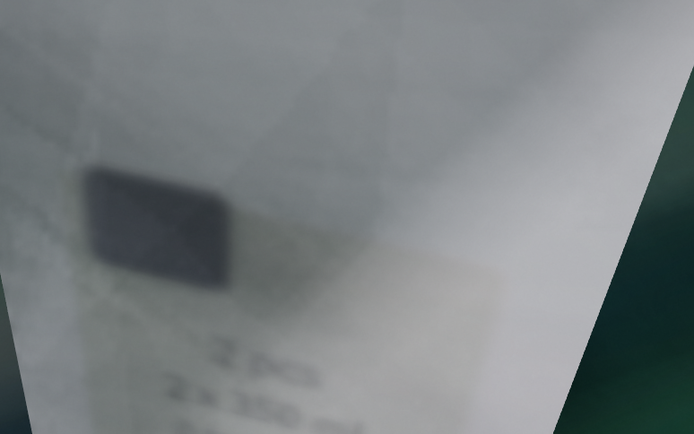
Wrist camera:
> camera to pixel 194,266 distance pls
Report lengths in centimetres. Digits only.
14.1
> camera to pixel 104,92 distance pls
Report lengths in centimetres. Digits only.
12.5
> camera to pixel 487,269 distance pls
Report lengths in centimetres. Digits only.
12.9
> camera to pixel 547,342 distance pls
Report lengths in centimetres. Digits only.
13.4
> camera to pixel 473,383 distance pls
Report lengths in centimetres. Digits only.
14.3
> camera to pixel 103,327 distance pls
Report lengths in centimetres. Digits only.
15.5
